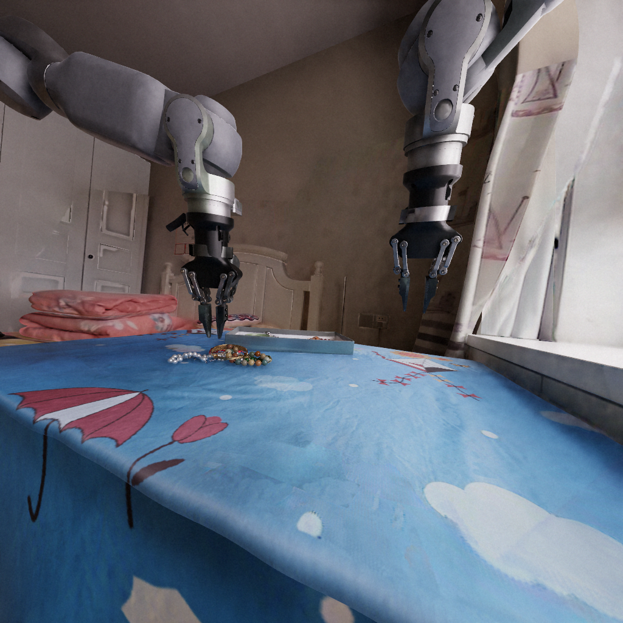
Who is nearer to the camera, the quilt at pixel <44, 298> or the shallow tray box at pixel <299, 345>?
the shallow tray box
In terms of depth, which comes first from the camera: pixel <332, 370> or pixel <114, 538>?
pixel <114, 538>
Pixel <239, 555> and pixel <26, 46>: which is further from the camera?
pixel <26, 46>
